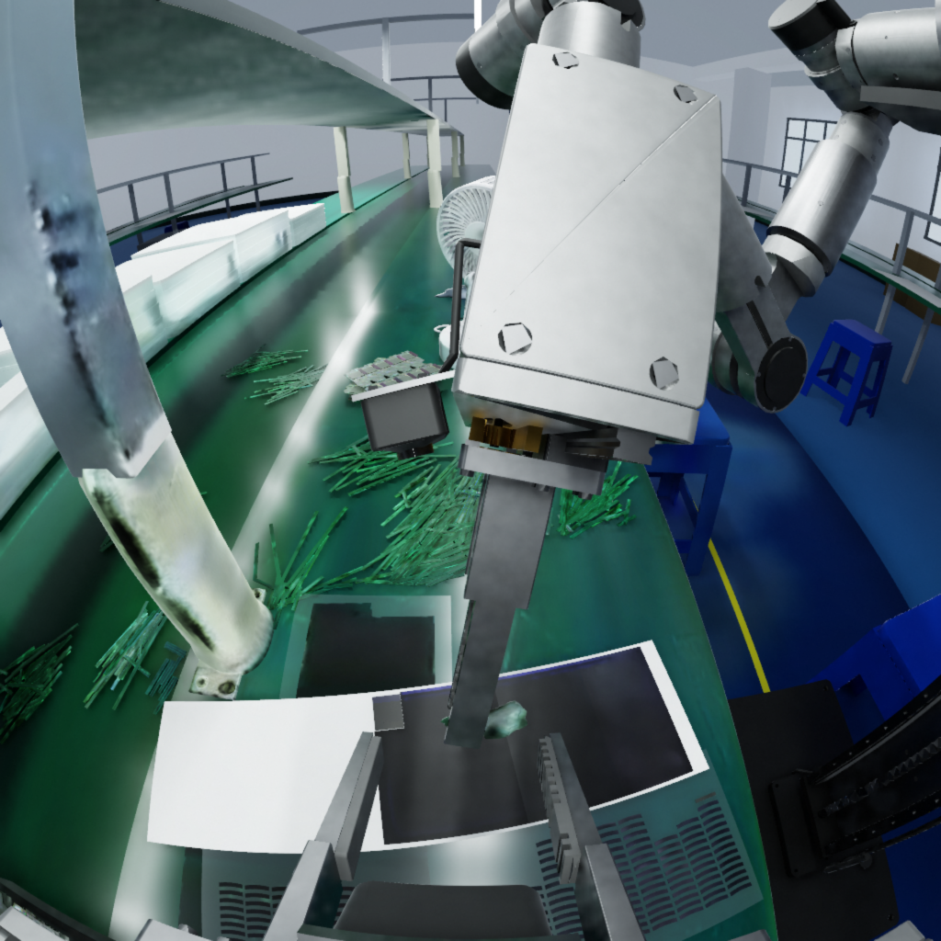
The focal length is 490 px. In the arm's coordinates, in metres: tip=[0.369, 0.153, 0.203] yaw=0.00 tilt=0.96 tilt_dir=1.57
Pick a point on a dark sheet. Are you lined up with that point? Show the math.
Dark sheet: pixel (394, 654)
Where the gripper would land, going straight down: (465, 823)
Offset right in the image ~ -0.051 m
Offset up in the image ~ 0.120 m
Image right, in the arm's axes = (cos(yaw), sin(yaw)) = (cos(0.00), sin(0.00)) = (1.000, 0.000)
Image up, in the arm's axes = (-sin(yaw), cos(yaw)) = (0.000, 1.000)
Move = offset right * image right + offset up * image up = -0.051 * (1.000, 0.000) + 0.120 * (0.000, 1.000) = (-0.051, 0.120) m
Target = tip + move = (0.369, 0.153) + (-0.051, 0.120) = (0.318, 0.273) m
Distance to move = sqrt((-0.051)**2 + 0.120**2) = 0.130 m
Lined up (within 0.02 m)? 0.130 >= 0.02, so no
